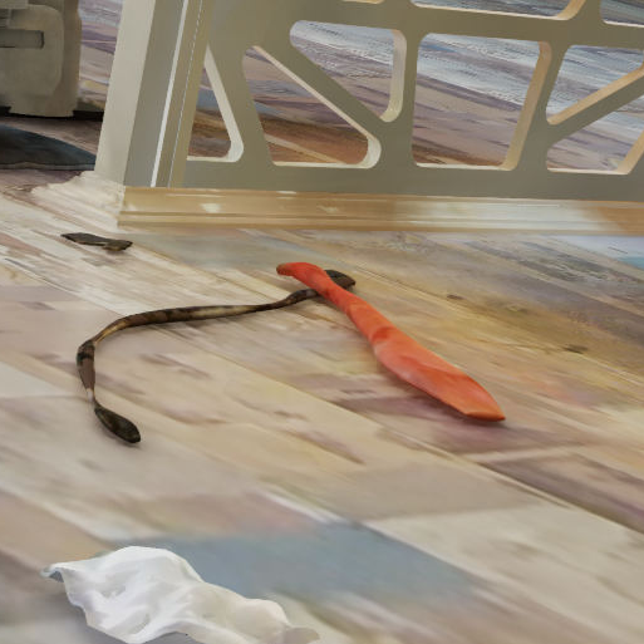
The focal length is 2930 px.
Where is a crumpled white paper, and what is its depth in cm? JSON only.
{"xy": [229, 622], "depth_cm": 126.9}
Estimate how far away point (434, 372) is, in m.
1.851
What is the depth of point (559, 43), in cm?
258.2
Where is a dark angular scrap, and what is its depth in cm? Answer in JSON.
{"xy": [117, 246], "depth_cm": 211.6}
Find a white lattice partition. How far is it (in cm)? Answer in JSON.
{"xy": [206, 195], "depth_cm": 230.8}
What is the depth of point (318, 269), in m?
2.102
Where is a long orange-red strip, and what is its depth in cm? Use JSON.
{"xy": [382, 339], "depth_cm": 191.9}
